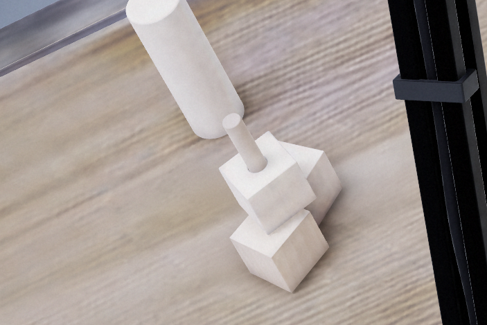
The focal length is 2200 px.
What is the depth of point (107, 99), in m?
1.194
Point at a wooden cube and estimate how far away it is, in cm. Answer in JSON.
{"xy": [280, 249], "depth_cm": 104.2}
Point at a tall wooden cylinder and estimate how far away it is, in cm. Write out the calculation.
Position in the image: (192, 75)
Edges: (160, 74), (211, 45)
Apparent size = √((211 − 160)² + (74 − 45)²) = 59 px
True size ≈ 2.9 cm
Depth = focal length × true size / apparent size = 2200 × 2.9 / 59 = 108.1 cm
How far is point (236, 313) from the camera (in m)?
1.063
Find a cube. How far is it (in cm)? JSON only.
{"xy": [267, 199], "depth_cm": 103.7}
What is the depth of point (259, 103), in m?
1.153
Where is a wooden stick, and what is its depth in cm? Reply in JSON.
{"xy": [244, 144], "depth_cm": 102.4}
